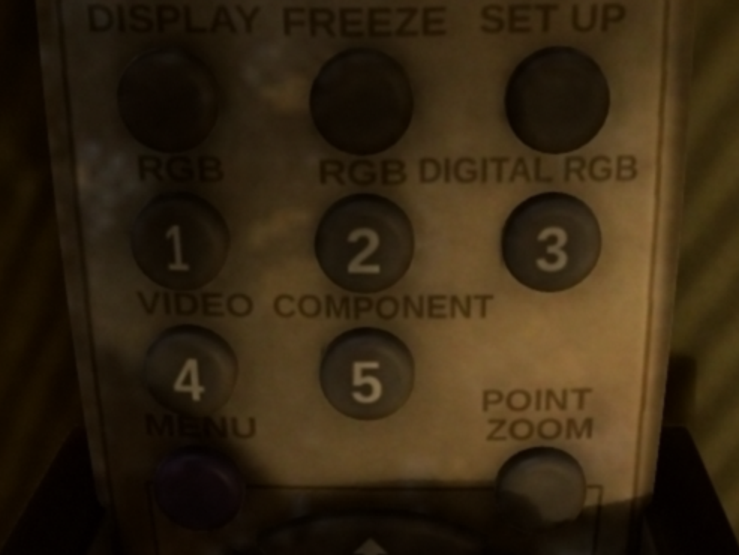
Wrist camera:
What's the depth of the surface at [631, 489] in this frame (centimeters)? 10.0 centimeters
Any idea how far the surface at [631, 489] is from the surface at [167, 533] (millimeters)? 38 millimeters
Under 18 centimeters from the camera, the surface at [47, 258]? yes
